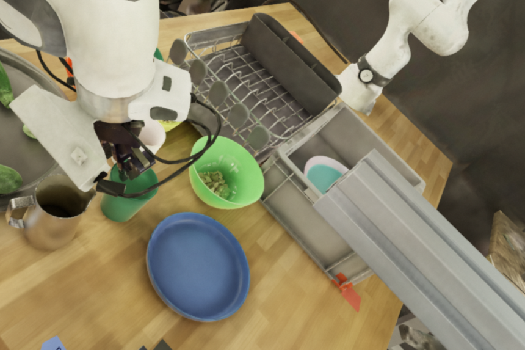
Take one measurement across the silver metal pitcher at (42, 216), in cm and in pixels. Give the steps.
True size: about 10.5 cm
Endpoints: (28, 242), (65, 174)
Apparent size = sqrt((65 - 28)^2 + (242 - 174)^2) = 77 px
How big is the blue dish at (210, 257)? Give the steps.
True size: about 18.7 cm
Endpoints: (156, 226), (239, 308)
Apparent size = sqrt((239 - 156)^2 + (308 - 226)^2) = 117 px
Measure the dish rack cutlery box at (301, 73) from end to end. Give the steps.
True size: about 29.9 cm
Endpoints: (249, 21), (331, 103)
Apparent size = sqrt((331 - 249)^2 + (103 - 21)^2) = 116 px
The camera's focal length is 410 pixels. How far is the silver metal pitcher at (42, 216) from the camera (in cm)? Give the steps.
Distance from the camera = focal length * true size / apparent size = 410 * 10.5 / 77 = 55.9 cm
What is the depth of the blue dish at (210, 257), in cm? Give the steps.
Distance from the camera = focal length * true size / apparent size = 410 * 18.7 / 117 = 65.5 cm
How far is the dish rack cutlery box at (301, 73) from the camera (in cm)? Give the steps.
Distance from the camera = focal length * true size / apparent size = 410 * 29.9 / 116 = 105.7 cm
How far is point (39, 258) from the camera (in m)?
0.555
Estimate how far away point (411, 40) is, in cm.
153.9
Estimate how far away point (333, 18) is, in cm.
167.0
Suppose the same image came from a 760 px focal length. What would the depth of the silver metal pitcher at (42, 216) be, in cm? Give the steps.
Distance from the camera = focal length * true size / apparent size = 760 * 10.5 / 77 = 103.6 cm
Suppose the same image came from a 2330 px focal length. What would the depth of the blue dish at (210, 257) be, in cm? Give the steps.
Distance from the camera = focal length * true size / apparent size = 2330 * 18.7 / 117 = 372.4 cm
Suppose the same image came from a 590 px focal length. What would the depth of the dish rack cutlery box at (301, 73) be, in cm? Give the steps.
Distance from the camera = focal length * true size / apparent size = 590 * 29.9 / 116 = 152.1 cm
